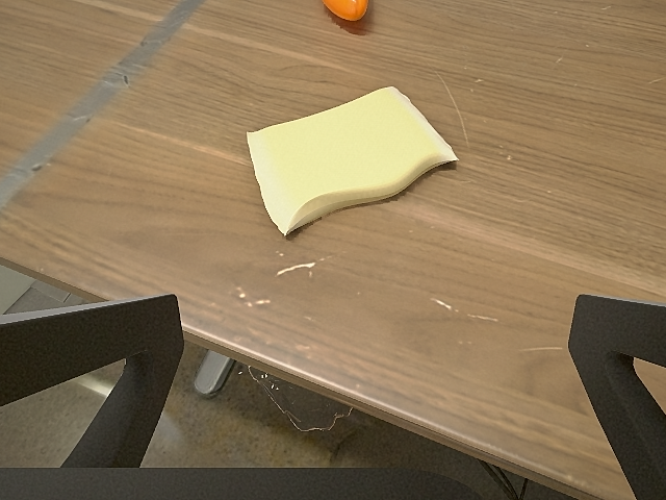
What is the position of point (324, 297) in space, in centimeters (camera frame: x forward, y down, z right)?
(24.1, 2.5, -0.4)

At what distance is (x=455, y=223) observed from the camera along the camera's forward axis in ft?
0.85

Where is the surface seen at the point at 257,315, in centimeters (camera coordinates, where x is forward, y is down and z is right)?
(23.8, 3.4, -3.9)

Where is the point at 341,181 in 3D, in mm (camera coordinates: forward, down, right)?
(258, -39, 5)

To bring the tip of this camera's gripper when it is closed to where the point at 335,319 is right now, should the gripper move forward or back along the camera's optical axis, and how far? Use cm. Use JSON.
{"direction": "forward", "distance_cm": 13.2}

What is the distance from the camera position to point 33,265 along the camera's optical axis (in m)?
0.26

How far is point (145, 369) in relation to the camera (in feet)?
0.30

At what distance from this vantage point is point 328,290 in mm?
243

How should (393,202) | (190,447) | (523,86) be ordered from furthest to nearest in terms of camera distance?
(190,447) → (523,86) → (393,202)

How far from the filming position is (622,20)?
345mm

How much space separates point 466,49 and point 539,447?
0.28 m

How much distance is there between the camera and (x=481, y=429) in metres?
0.20

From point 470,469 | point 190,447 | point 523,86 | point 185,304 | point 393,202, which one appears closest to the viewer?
point 185,304

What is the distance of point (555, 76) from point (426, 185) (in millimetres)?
142

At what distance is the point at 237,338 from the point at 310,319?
38 millimetres

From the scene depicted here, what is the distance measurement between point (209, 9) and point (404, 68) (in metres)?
0.17

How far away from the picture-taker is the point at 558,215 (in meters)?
0.26

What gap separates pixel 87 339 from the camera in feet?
0.23

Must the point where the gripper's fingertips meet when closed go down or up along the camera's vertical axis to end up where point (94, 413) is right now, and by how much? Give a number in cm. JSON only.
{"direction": "down", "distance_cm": 36.4}

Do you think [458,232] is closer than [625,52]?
Yes

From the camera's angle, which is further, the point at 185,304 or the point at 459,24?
the point at 459,24

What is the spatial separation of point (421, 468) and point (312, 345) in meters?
0.88

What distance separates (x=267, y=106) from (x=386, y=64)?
0.313ft

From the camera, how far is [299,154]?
0.887 ft

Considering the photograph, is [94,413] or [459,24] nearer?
[459,24]

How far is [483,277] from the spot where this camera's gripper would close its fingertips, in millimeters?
157

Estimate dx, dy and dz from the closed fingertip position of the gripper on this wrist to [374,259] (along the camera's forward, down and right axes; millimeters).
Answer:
(148, -11, 13)
